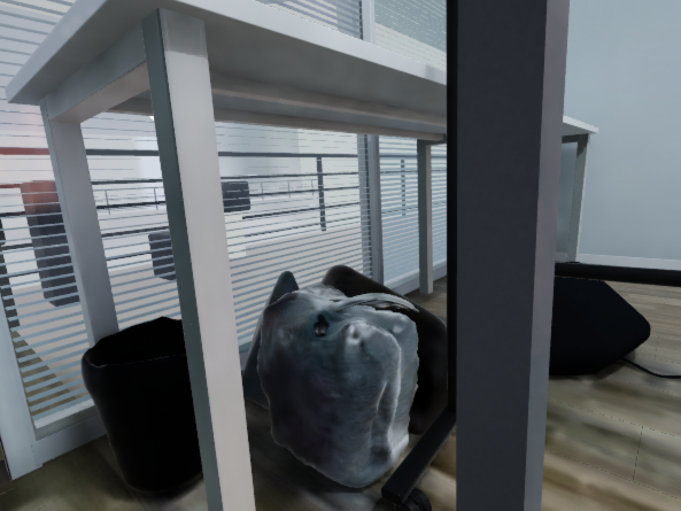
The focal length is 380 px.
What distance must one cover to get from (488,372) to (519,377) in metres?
0.023

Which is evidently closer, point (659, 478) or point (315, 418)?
point (315, 418)

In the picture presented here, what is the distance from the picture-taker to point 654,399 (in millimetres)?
935

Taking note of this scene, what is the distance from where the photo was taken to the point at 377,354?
0.609m

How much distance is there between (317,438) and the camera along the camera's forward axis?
67.1cm

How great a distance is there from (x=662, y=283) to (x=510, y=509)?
0.450 m

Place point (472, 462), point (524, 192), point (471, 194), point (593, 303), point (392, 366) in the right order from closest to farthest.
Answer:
point (524, 192) < point (471, 194) < point (472, 462) < point (392, 366) < point (593, 303)

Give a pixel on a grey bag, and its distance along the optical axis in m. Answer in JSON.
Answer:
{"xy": [339, 366], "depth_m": 0.604}

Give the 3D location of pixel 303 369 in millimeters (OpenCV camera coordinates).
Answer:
(-64, 195, 649)

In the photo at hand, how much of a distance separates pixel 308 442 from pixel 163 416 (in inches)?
10.38

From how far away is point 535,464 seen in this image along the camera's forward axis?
0.317 m

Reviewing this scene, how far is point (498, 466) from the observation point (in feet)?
1.010

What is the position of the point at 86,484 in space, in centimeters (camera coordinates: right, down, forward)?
(-50.8, 45.8, 74.5)

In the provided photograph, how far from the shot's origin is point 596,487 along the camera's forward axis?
683 millimetres

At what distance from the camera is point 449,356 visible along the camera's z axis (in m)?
0.783

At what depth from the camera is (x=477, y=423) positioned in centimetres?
31.4

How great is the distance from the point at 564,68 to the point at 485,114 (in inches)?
2.72

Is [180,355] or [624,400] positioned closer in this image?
[180,355]
